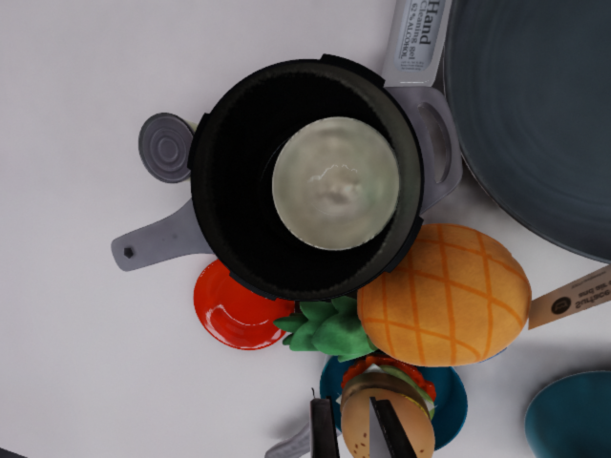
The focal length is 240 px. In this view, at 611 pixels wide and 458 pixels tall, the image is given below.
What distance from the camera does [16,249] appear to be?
0.294 metres

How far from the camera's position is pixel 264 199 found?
201mm

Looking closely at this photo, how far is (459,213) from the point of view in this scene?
18.1 cm

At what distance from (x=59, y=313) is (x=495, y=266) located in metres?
0.451

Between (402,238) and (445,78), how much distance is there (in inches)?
3.77

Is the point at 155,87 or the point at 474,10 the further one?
the point at 155,87

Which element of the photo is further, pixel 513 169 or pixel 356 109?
pixel 513 169

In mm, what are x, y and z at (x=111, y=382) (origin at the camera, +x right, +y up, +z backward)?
(-249, -196, -309)

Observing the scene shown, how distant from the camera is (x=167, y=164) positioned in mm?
156

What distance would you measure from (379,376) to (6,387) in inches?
21.82

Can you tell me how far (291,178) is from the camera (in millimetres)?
175

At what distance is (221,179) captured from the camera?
0.149 metres

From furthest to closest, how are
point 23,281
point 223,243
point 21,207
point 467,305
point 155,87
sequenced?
1. point 23,281
2. point 21,207
3. point 155,87
4. point 223,243
5. point 467,305

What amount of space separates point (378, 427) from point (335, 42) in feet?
0.723

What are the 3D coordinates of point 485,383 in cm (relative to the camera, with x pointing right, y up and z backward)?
(15.2, -13.0, -20.4)

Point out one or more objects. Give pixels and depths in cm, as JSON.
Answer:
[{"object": "black pot", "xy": [222, 162], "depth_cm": 14.7}, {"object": "orange plush toy", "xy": [464, 311], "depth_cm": 11.7}]

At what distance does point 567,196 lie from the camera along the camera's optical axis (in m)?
0.159

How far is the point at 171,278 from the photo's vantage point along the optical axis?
0.252 metres
